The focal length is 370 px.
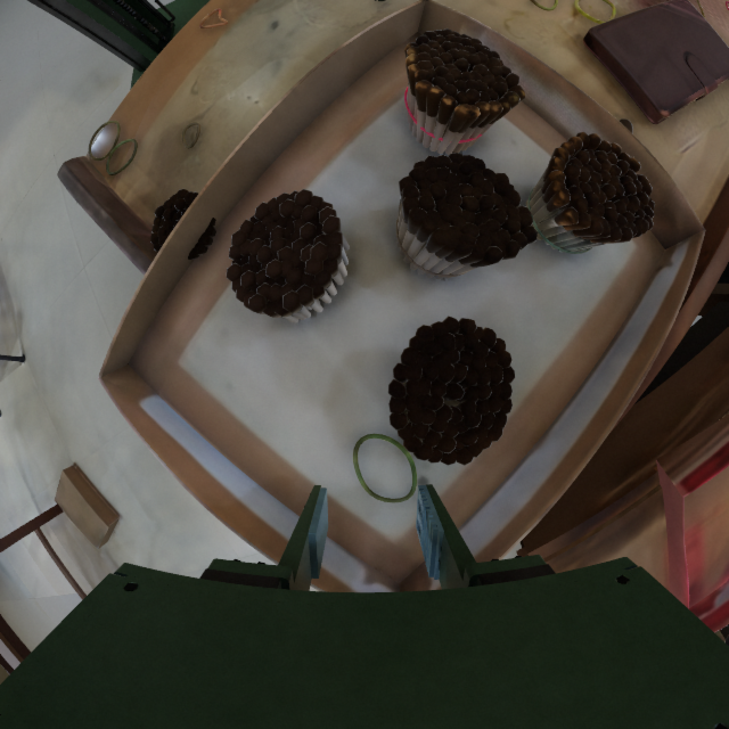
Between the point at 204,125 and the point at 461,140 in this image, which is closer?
the point at 461,140

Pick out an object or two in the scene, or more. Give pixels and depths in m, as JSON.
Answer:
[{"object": "brown case", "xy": [657, 85], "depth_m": 0.160}, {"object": "green rubber band", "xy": [415, 478], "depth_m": 0.214}]

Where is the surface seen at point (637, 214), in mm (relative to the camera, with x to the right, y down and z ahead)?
(144, -79, 148)

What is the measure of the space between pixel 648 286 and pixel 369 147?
8.22 inches

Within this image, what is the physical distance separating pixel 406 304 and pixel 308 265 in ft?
0.256

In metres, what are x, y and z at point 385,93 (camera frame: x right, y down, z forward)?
(0.014, -0.178, 0.199)

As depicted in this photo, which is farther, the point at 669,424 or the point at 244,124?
the point at 669,424

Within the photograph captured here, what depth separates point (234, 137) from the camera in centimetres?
23.2

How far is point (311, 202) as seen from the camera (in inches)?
5.89

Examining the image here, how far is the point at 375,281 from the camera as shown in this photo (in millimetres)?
209

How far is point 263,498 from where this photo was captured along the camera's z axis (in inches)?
8.43

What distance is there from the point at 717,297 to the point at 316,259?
0.655 metres

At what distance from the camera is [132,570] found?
81 mm

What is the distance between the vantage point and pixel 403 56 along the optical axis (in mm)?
196

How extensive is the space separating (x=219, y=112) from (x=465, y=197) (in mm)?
216

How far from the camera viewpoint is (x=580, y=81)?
189 millimetres

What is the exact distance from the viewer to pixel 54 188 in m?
1.051

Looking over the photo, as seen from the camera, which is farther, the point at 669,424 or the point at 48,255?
the point at 48,255
